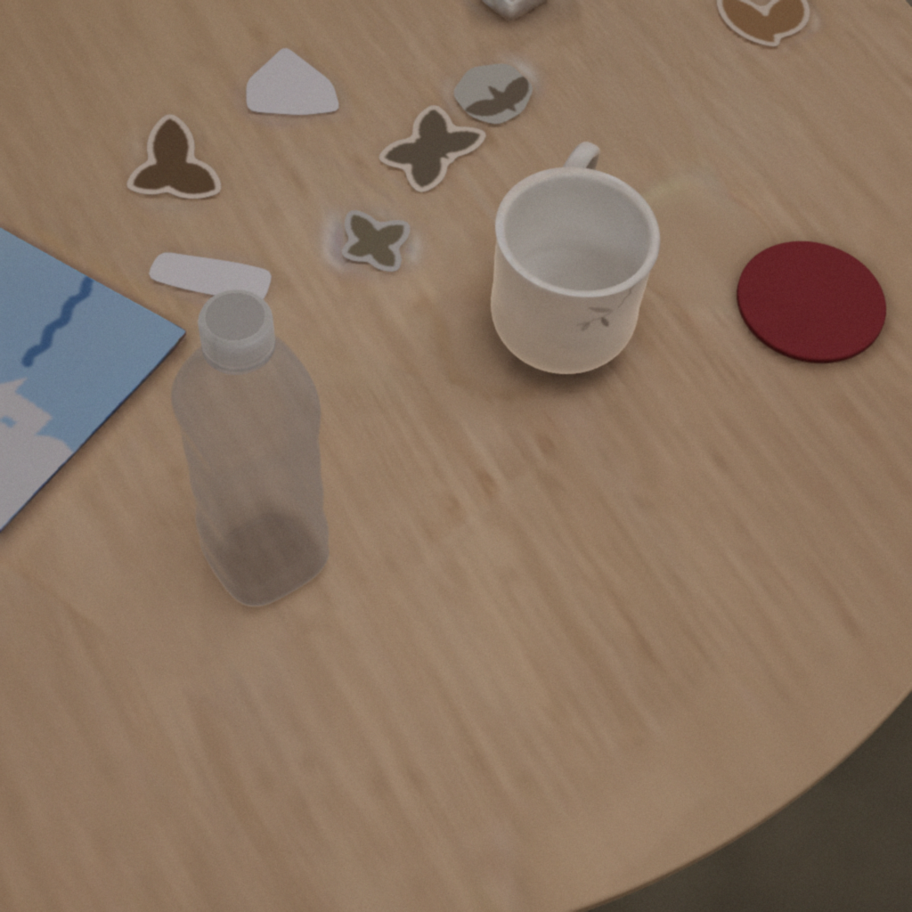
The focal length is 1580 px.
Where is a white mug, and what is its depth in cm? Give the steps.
Location: (565, 237)
Endpoints: (569, 373), (582, 142)
Apparent size = √((582 − 569)² + (373 − 142)²) = 231 px
True size ≈ 13.6 cm
Distance = focal length × true size / apparent size = 1580 × 13.6 / 231 = 93.0 cm
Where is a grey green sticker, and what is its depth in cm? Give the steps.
Location: (360, 248)
Endpoints: (348, 235), (399, 247)
Apparent size = √((399 − 348)² + (247 − 235)²) = 52 px
True size ≈ 3.4 cm
Distance = focal length × true size / apparent size = 1580 × 3.4 / 52 = 103.3 cm
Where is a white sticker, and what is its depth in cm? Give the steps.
Location: (191, 268)
Endpoints: (151, 266), (268, 286)
Apparent size = √((268 − 151)² + (286 − 266)²) = 119 px
True size ≈ 7.5 cm
Distance = focal length × true size / apparent size = 1580 × 7.5 / 119 = 99.6 cm
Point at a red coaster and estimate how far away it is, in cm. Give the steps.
Location: (833, 288)
Endpoints: (740, 278), (882, 326)
Apparent size = √((882 − 740)² + (326 − 278)²) = 150 px
True size ≈ 9.2 cm
Distance = focal length × true size / apparent size = 1580 × 9.2 / 150 = 96.9 cm
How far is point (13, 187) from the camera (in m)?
1.018
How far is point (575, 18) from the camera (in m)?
1.121
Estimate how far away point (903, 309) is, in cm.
99.6
